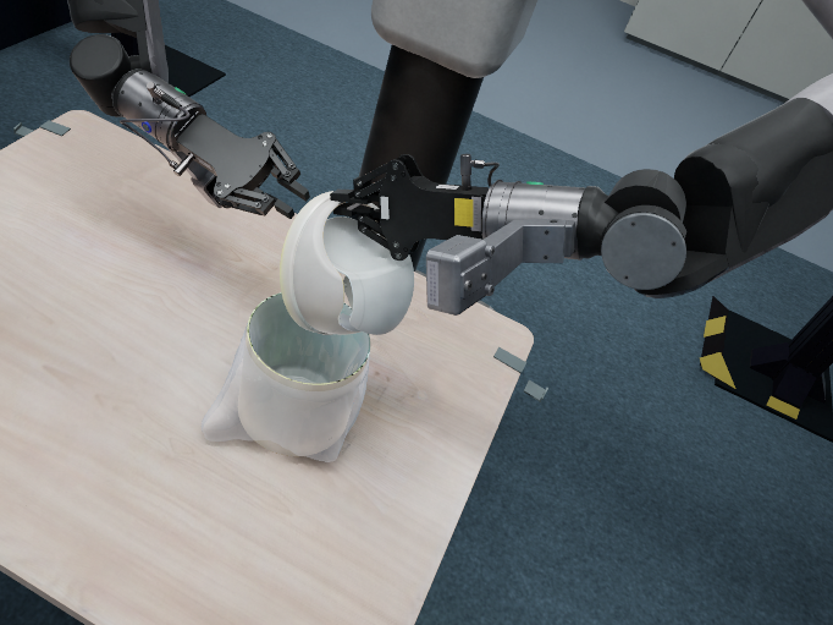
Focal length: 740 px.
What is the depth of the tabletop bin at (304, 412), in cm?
78.9
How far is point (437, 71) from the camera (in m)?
0.924
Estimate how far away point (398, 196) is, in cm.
63.2
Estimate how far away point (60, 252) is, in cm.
95.4
